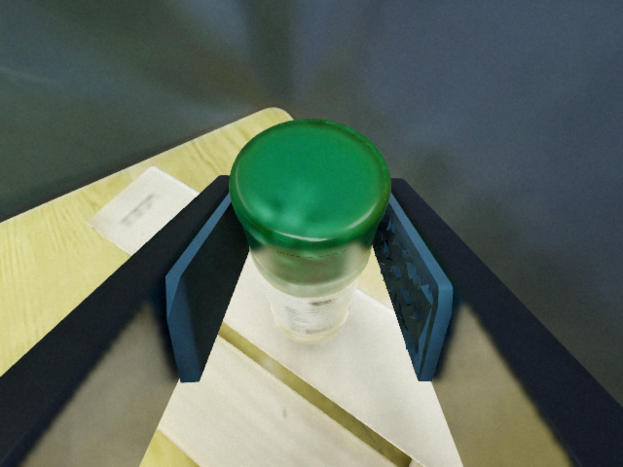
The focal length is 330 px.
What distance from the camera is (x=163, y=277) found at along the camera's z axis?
0.152 feet

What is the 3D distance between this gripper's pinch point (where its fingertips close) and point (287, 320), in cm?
4.7

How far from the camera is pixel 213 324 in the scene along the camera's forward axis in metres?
0.060

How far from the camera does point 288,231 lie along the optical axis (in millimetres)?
63

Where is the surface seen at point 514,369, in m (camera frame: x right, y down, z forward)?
(0.020, 0.013, 0.032)

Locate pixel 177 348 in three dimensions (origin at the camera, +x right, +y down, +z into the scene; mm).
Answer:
(-20, 17, 48)

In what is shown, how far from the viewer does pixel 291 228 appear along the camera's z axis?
0.064 metres

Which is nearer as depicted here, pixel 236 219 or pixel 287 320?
pixel 236 219

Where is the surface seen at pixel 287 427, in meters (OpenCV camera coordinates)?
(-0.016, 0.126, 0.215)

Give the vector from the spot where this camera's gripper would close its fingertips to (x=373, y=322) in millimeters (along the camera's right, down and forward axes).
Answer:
(35, 57, 91)

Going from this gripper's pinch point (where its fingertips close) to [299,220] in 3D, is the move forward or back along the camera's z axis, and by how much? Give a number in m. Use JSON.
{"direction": "back", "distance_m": 0.032}

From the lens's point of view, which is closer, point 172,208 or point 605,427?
point 605,427

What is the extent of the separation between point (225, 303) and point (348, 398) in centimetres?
12.7

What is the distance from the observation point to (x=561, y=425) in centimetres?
2.6

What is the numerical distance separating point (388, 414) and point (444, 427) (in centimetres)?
2.7

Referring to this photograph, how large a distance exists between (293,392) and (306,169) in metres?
0.198

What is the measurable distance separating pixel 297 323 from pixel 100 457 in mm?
87

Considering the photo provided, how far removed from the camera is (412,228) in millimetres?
62

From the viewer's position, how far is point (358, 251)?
0.240 ft

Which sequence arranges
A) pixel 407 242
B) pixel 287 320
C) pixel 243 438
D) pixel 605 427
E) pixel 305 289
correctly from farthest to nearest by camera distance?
1. pixel 243 438
2. pixel 287 320
3. pixel 305 289
4. pixel 407 242
5. pixel 605 427

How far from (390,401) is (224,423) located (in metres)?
0.115

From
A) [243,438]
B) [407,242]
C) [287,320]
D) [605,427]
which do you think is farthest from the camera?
[243,438]

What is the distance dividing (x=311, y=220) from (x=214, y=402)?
0.206m

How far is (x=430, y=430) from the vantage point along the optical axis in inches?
6.36

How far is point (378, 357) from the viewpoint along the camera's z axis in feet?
0.583

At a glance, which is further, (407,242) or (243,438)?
(243,438)

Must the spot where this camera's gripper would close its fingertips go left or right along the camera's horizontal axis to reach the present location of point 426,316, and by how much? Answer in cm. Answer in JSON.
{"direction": "right", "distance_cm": 1.7}
